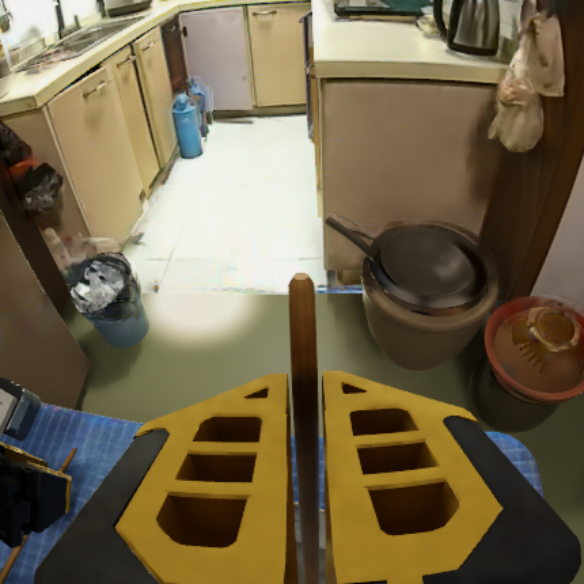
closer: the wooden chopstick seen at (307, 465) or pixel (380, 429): pixel (380, 429)
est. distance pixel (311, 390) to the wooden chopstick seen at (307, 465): 2.9 centimetres
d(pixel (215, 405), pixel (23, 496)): 32.1 centimetres
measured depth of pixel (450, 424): 6.4 centimetres
